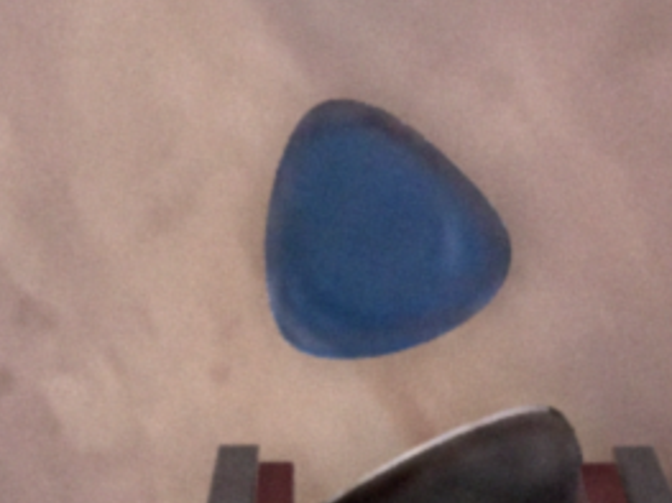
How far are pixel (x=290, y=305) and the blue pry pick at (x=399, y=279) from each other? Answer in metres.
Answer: 0.014 m.
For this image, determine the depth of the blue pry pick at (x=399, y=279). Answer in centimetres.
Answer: 17.4 cm.
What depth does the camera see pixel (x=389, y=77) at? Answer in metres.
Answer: 0.177 m.
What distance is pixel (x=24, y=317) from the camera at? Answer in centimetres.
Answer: 17.5 cm.
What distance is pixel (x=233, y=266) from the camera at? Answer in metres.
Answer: 0.175 m.
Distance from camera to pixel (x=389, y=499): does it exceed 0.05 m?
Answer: Yes.
